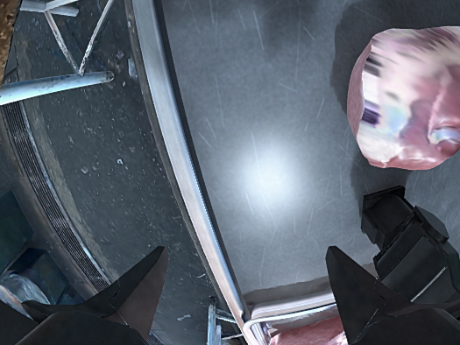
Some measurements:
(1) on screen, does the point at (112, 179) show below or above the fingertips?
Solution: above
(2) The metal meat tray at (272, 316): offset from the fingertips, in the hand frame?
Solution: right 4.0 cm, down 26.4 cm and forward 11.3 cm
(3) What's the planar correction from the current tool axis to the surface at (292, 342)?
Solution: right 9.2 cm and down 40.4 cm
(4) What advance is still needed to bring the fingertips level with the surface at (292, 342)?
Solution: around 12.1 cm
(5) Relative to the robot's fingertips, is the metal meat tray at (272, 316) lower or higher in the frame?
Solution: lower
